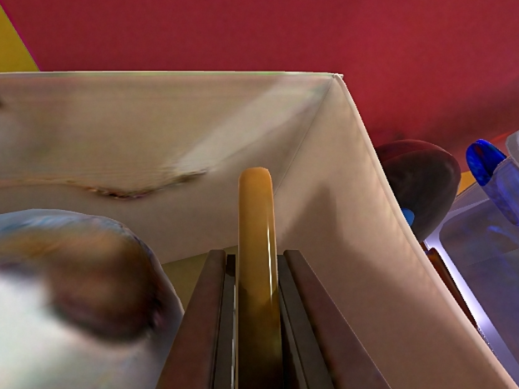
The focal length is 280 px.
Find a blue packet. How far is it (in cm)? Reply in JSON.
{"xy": [482, 155], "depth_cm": 21.9}
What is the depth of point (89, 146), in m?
0.103
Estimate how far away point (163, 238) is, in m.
0.209
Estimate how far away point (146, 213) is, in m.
0.168
